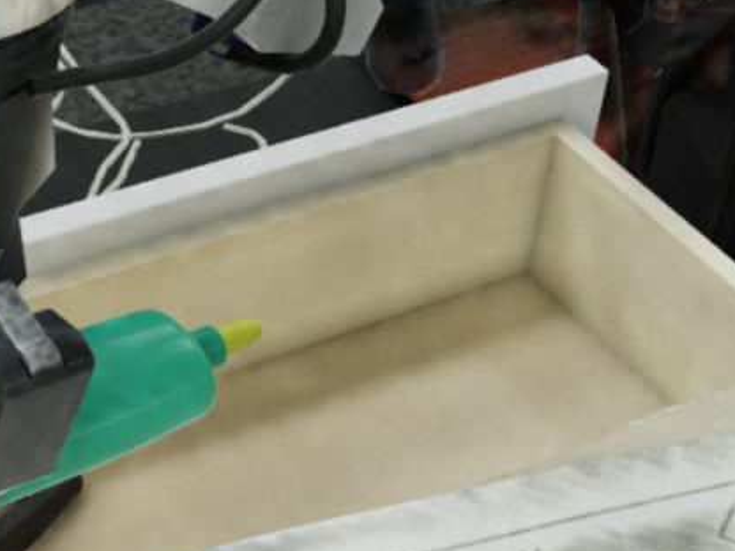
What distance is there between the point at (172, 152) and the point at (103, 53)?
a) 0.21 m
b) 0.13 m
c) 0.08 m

a) 0.21 m

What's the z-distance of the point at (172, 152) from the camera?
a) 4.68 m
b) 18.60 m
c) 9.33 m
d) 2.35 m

d) 2.35 m

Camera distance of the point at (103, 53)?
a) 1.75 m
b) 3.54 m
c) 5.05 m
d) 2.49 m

d) 2.49 m

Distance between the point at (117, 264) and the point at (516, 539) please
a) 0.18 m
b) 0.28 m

b) 0.28 m

